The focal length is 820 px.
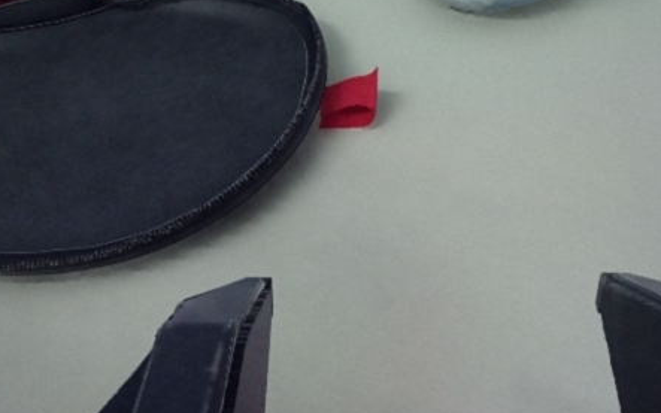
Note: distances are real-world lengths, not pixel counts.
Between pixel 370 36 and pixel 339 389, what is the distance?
0.174m

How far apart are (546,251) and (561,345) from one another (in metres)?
0.035

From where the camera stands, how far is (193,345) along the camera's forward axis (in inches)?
2.97

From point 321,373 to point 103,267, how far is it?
0.293 ft

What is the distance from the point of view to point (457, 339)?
23.4 centimetres

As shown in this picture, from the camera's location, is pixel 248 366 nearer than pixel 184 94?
Yes

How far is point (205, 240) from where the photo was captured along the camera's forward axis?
10.91 inches

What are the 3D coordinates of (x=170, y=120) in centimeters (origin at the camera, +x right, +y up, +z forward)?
(-6.3, 3.4, 32.5)

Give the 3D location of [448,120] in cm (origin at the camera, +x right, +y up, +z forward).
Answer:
(4.3, 3.2, 30.3)

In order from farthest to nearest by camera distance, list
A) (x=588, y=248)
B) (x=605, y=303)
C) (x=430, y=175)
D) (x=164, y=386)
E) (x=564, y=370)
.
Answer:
(x=430, y=175), (x=588, y=248), (x=564, y=370), (x=605, y=303), (x=164, y=386)

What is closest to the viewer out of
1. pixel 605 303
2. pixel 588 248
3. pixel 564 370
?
pixel 605 303

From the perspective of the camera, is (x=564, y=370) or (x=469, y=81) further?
(x=469, y=81)

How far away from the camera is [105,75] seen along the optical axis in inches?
14.04

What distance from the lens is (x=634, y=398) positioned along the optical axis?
95 millimetres

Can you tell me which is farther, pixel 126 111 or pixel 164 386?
pixel 126 111

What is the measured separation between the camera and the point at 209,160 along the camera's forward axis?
11.92 inches

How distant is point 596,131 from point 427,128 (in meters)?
0.059

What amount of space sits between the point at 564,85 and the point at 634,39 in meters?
0.039

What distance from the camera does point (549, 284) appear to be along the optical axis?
24.3cm

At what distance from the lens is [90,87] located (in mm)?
351

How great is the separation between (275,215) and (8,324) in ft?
0.307

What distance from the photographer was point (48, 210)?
29.6 cm

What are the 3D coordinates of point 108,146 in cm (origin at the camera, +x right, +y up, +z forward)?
(-8.6, 2.3, 31.8)
